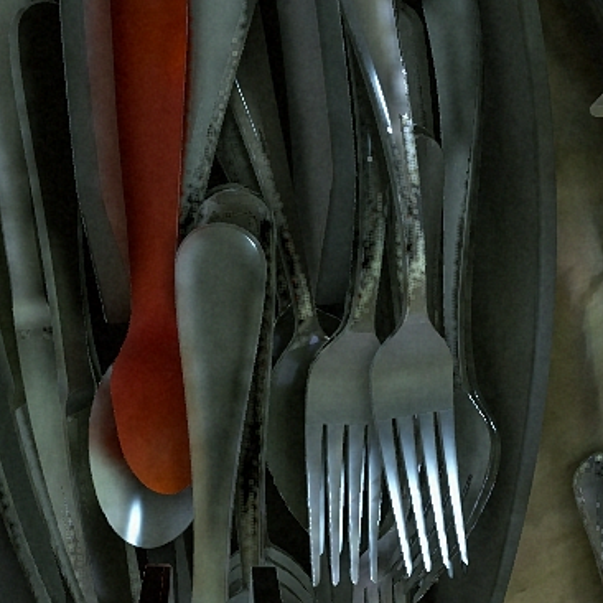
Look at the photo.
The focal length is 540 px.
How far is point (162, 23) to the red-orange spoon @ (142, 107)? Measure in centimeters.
2.6
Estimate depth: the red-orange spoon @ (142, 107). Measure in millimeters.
139
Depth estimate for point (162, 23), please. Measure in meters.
0.136
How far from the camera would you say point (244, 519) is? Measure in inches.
6.1
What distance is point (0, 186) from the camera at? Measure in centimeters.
13.9
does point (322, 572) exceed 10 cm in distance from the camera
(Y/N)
Y
